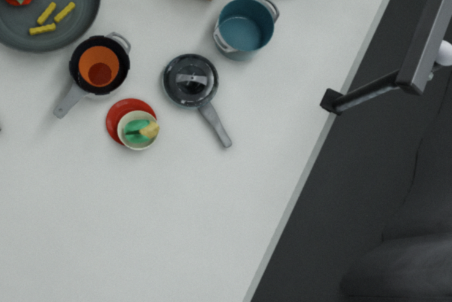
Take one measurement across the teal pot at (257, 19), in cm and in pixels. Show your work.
Real span ~ 11.9 cm
Edges: (218, 17), (271, 36)
Apparent span = sqrt((271 - 218)**2 + (36 - 17)**2) = 56 px
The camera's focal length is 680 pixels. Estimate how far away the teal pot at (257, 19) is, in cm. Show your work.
Depth = focal length * real span / apparent span = 680 * 11.9 / 56 = 144.5 cm
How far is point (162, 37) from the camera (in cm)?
143.2
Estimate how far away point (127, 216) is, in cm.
133.3
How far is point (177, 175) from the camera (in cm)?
136.1
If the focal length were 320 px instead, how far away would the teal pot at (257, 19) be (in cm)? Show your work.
Depth = focal length * real span / apparent span = 320 * 11.9 / 56 = 68.0 cm
